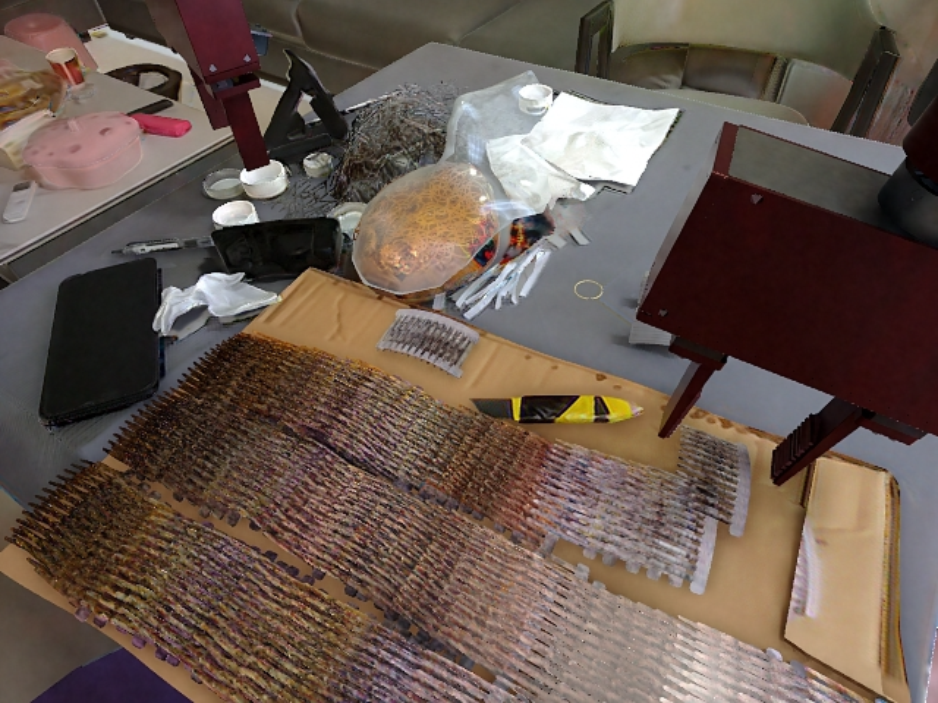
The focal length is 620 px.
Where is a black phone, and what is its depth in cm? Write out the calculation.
Pixel: (79, 377)
Edges: (49, 343), (157, 341)
Span in pixels = √((157 − 49)² + (343 − 341)²) = 108 px
Actual span ≈ 8.4 cm
Distance = focal length × actual span / span in pixels = 620 × 8.4 / 108 = 48.2 cm
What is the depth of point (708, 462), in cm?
36.3
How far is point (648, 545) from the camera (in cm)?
33.9
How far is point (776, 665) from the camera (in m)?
0.290
